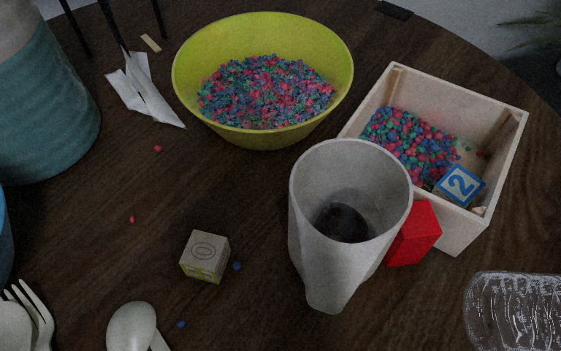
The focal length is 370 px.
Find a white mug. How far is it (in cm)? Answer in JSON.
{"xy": [376, 198], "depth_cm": 29.1}
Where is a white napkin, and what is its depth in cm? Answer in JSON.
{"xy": [156, 107], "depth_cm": 39.4}
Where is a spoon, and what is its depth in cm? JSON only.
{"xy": [124, 327], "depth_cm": 27.5}
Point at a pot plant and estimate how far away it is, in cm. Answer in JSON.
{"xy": [550, 23], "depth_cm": 91.9}
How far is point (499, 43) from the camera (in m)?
1.16
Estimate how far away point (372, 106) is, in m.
0.36
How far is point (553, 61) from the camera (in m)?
1.14
